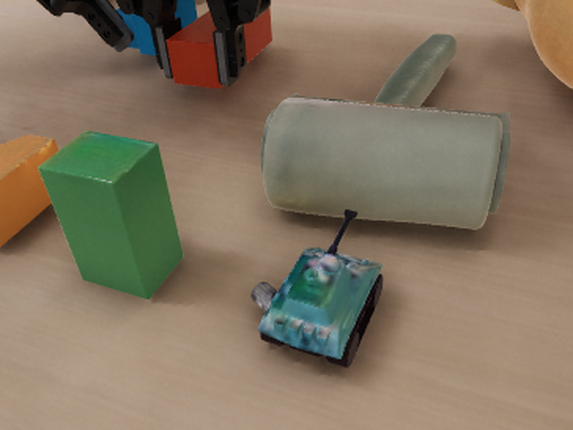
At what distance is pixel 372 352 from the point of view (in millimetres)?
220

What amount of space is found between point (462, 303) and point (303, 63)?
0.858 feet

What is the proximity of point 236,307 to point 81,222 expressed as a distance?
0.07m

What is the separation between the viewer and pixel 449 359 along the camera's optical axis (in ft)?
0.71

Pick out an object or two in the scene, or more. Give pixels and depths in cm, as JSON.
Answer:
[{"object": "green toy block", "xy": [121, 221], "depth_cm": 22.0}, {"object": "red toy block", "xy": [191, 41], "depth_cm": 37.6}]

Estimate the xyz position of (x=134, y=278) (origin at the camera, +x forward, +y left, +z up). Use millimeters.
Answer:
(241, 66, -27)

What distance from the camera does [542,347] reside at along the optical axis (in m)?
0.22

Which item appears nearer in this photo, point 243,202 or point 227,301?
point 227,301

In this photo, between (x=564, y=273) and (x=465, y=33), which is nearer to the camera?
(x=564, y=273)

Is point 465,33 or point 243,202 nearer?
point 243,202

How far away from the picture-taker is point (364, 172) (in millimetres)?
254

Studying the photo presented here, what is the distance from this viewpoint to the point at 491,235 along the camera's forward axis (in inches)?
10.65

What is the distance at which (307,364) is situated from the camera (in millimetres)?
217

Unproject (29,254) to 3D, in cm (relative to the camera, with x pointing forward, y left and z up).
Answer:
(27.8, 12.9, -2.0)

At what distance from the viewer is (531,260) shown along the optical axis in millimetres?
256

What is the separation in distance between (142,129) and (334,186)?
0.551ft

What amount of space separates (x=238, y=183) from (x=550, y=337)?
17.4cm

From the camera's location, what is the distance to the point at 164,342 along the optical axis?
9.01 inches
